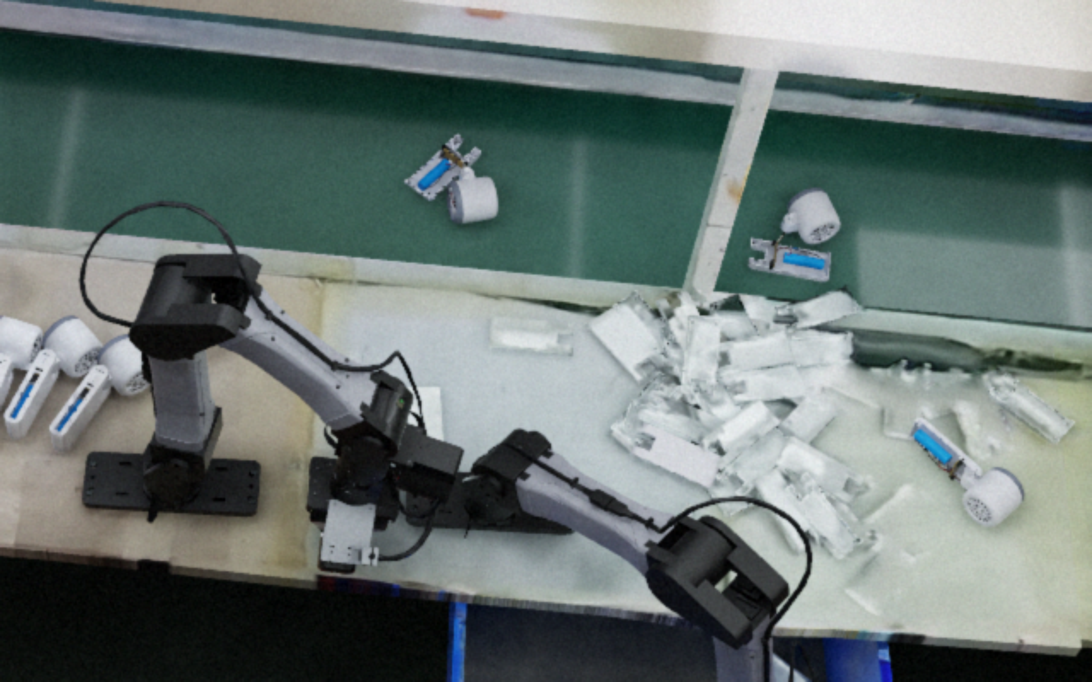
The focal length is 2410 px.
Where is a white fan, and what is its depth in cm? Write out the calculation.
Position in the image: (809, 220)
Edges: (795, 194), (820, 243)
Size in pixels = √((820 − 795)² + (243 − 194)²) = 55 px
Physical size ≈ 7.2 cm
Distance = focal length × physical size / size in pixels = 2410 × 7.2 / 55 = 315.5 cm
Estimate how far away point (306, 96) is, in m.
3.14
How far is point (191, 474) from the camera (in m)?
2.66
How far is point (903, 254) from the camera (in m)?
3.11
